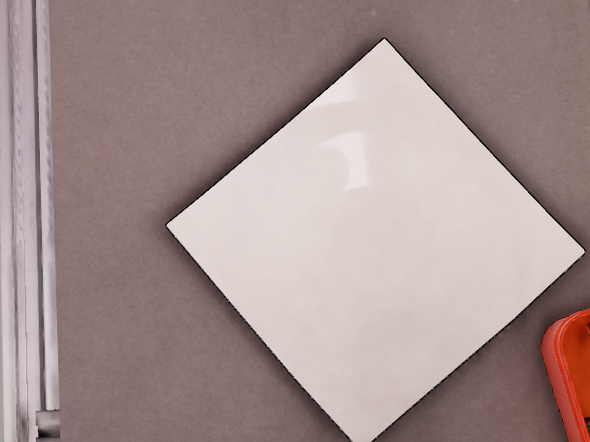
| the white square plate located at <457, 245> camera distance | 82 cm |
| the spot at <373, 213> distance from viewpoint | 83 cm |
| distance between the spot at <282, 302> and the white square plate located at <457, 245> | 13 cm |
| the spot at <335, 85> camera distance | 84 cm |
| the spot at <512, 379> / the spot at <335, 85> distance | 25 cm |
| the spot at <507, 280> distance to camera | 81 cm |
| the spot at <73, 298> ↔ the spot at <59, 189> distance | 8 cm |
